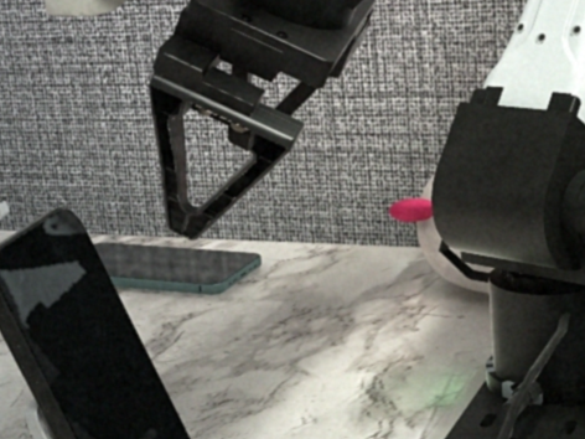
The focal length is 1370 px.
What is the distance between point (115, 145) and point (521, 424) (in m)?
0.58

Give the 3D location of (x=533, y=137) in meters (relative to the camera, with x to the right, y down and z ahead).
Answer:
(0.114, -0.039, 0.645)

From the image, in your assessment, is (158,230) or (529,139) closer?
(529,139)

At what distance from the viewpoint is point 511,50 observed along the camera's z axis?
680mm

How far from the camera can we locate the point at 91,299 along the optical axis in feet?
1.68

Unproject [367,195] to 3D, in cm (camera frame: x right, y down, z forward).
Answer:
(5.9, -1.9, 108.4)

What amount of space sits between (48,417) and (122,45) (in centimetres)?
69.4

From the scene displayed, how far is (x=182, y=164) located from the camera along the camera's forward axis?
0.58m

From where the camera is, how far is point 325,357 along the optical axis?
802 mm

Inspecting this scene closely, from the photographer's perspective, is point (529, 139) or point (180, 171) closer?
point (180, 171)

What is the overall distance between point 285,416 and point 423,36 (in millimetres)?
398

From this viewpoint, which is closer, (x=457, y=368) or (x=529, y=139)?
(x=529, y=139)

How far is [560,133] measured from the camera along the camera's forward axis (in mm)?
636

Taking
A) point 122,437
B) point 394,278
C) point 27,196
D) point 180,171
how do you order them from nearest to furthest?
1. point 122,437
2. point 180,171
3. point 394,278
4. point 27,196

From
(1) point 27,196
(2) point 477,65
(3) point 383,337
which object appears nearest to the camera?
(3) point 383,337

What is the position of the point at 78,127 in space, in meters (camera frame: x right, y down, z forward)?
(-0.182, -0.079, 1.172)

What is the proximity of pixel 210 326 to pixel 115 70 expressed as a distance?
1.132ft

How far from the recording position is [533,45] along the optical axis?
0.67 metres

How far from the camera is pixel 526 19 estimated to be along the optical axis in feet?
2.24

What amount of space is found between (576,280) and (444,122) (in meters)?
0.39

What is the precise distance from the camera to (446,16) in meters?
1.01

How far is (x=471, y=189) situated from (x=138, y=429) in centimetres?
22.5

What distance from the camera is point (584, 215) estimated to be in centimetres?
63.2
